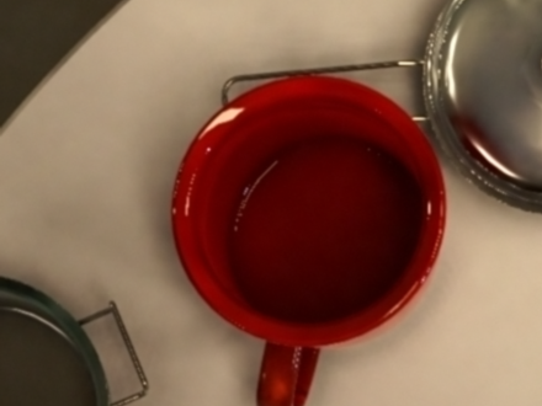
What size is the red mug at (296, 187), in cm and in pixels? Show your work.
Actual span ~ 9.3 cm
Opposite edges: (247, 91), (374, 338)
Span in pixels = sqrt((374 - 247)**2 + (338 - 91)**2) = 278 px
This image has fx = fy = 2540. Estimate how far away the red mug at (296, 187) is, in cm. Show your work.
Distance from the camera = focal length * actual span / span in pixels = 2540 * 9.3 / 278 = 85.0 cm
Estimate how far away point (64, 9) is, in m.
1.697
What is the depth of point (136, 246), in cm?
92.1
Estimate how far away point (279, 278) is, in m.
0.914
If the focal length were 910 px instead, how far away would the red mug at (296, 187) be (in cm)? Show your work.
Distance from the camera = focal length * actual span / span in pixels = 910 * 9.3 / 278 = 30.4 cm
